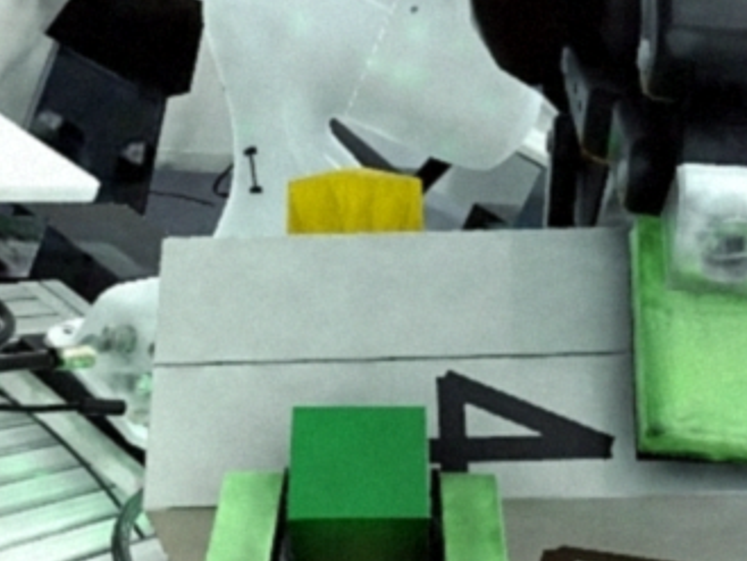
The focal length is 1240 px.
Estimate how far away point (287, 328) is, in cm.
18.2
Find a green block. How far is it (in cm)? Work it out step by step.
Pixel: (359, 498)
Edge pixels: (291, 541), (428, 541)
Size in the image = 428 - 291 = 137 px
Actual size ≈ 1.6 cm
Distance from the camera = focal length × actual size / size in the image = 1240 × 1.6 / 137 = 14.5 cm
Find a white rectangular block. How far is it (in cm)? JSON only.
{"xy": [580, 287], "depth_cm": 18.6}
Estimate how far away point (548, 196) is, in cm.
25.3
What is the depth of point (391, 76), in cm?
86.0
